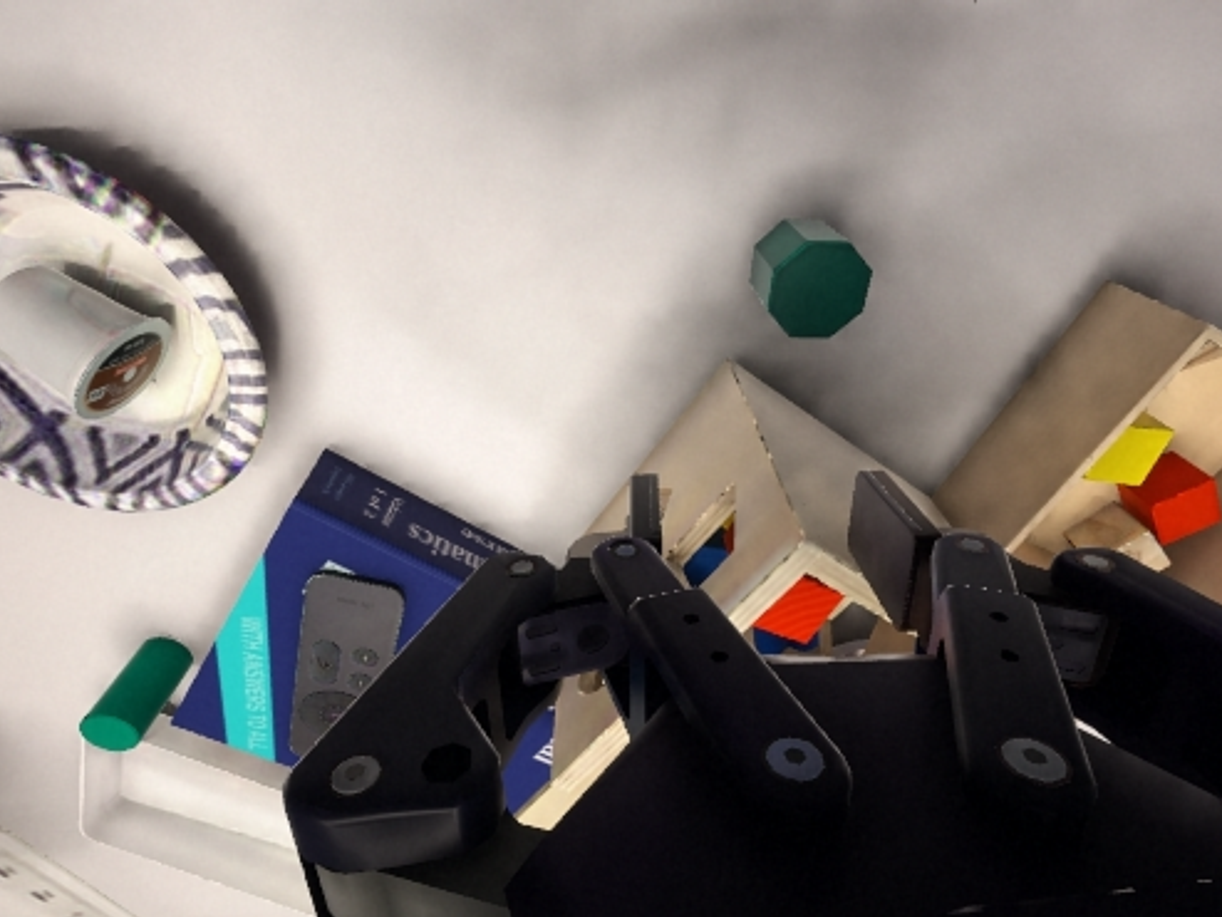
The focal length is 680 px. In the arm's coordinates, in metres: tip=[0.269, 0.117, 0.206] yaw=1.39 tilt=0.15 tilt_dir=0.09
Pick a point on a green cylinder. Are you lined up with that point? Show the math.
Green cylinder: at (159, 672)
Where the gripper would land: (685, 310)
Offset right in the image ~ -0.291 m
Offset up in the image ~ -0.191 m
Image right, in the arm's axes = (cos(yaw), sin(yaw)) = (cos(1.39), sin(1.39)) = (0.180, 0.984)
Image up, in the arm's axes = (-sin(yaw), cos(yaw)) = (-0.984, 0.180)
Move = offset right * image right + offset up * image up = -0.291 * (0.180, 0.984) + (-0.191) * (-0.984, 0.180) = (0.136, -0.321) m
Target = tip + move = (0.269, 0.117) + (0.136, -0.321) = (0.405, -0.204) m
Length of the move = sqrt(0.136**2 + (-0.321)**2) = 0.349 m
Lined up (within 0.02 m)? 0.349 >= 0.02, so no
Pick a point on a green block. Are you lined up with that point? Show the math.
Green block: at (814, 303)
Where the gripper would land: (685, 310)
Offset right in the image ~ 0.044 m
Offset up in the image ~ 0.014 m
Image right, in the arm's axes = (cos(yaw), sin(yaw)) = (cos(1.39), sin(1.39)) = (0.180, 0.984)
Image up, in the arm's axes = (-sin(yaw), cos(yaw)) = (-0.984, 0.180)
Move = offset right * image right + offset up * image up = 0.044 * (0.180, 0.984) + 0.014 * (-0.984, 0.180) = (-0.006, 0.046) m
Target = tip + move = (0.269, 0.117) + (-0.006, 0.046) = (0.263, 0.163) m
Length of the move = sqrt((-0.006)**2 + 0.046**2) = 0.046 m
Lined up (within 0.02 m)? 0.046 >= 0.02, so no
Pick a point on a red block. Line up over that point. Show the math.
Red block: at (1191, 506)
Where the gripper would land: (685, 310)
Offset right in the image ~ 0.242 m
Offset up in the image ~ -0.092 m
Image right, in the arm's axes = (cos(yaw), sin(yaw)) = (cos(1.39), sin(1.39)) = (0.180, 0.984)
Image up, in the arm's axes = (-sin(yaw), cos(yaw)) = (-0.984, 0.180)
Move = offset right * image right + offset up * image up = 0.242 * (0.180, 0.984) + (-0.092) * (-0.984, 0.180) = (0.134, 0.222) m
Target = tip + move = (0.269, 0.117) + (0.134, 0.222) = (0.403, 0.339) m
Length of the move = sqrt(0.134**2 + 0.222**2) = 0.259 m
Lined up before moving (within 0.02 m)? 0.259 >= 0.02, so no
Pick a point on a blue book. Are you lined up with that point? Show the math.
Blue book: at (239, 710)
Where the gripper would land: (685, 310)
Offset right in the image ~ -0.240 m
Offset up in the image ~ -0.197 m
Image right, in the arm's axes = (cos(yaw), sin(yaw)) = (cos(1.39), sin(1.39)) = (0.180, 0.984)
Image up, in the arm's axes = (-sin(yaw), cos(yaw)) = (-0.984, 0.180)
Move = offset right * image right + offset up * image up = -0.240 * (0.180, 0.984) + (-0.197) * (-0.984, 0.180) = (0.151, -0.272) m
Target = tip + move = (0.269, 0.117) + (0.151, -0.272) = (0.420, -0.155) m
Length of the move = sqrt(0.151**2 + (-0.272)**2) = 0.311 m
Lined up (within 0.02 m)? 0.311 >= 0.02, so no
